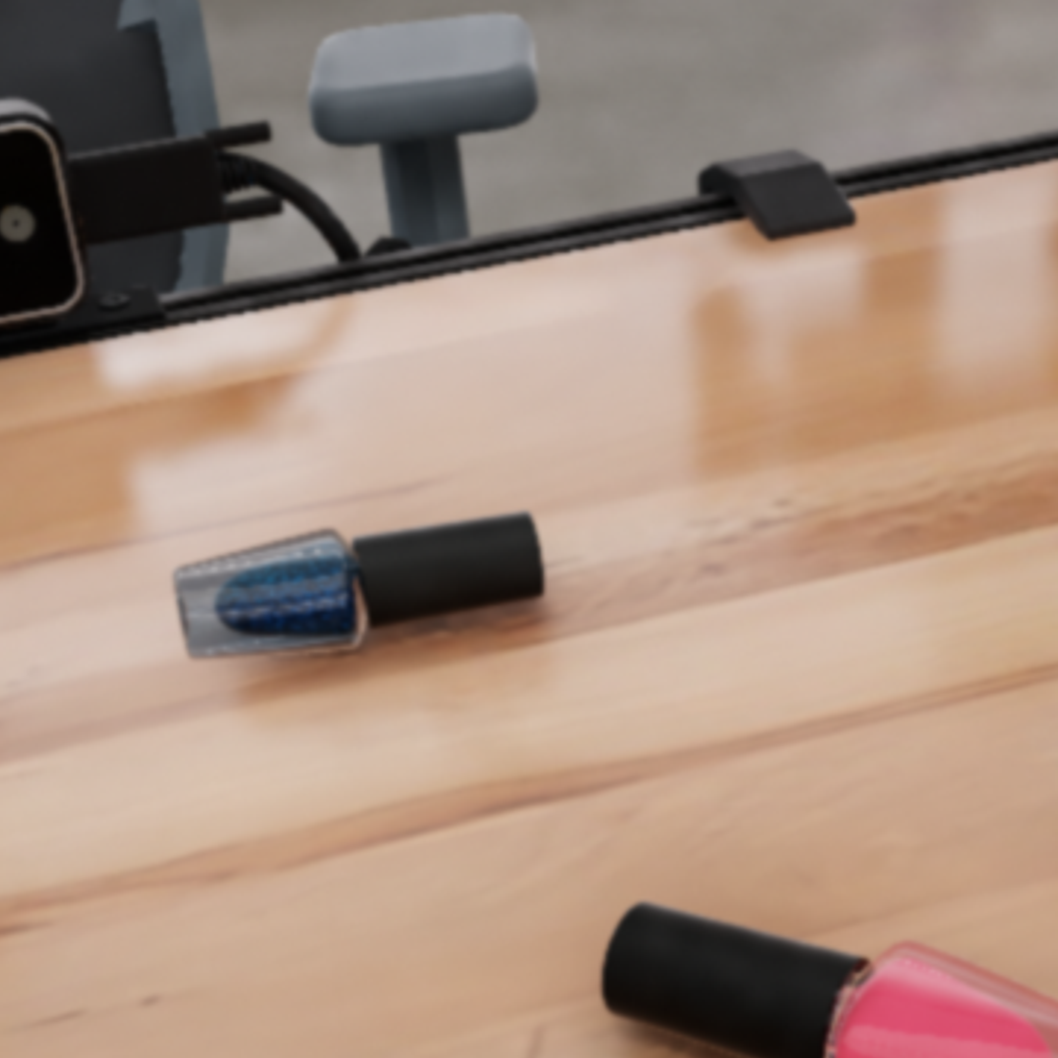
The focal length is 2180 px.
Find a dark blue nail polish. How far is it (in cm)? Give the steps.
Pixel: (286, 574)
Endpoints: (179, 615), (361, 584)
Apparent size = sqrt((361 - 179)^2 + (615 - 584)^2) = 185 px
True size ≈ 3.0 cm
Depth = focal length * true size / apparent size = 2180 * 3.0 / 185 = 35.4 cm
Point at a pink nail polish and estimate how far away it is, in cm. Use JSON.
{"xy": [994, 1035], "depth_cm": 24.9}
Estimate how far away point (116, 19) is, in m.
1.24
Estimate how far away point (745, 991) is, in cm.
26.3
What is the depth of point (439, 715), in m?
0.35
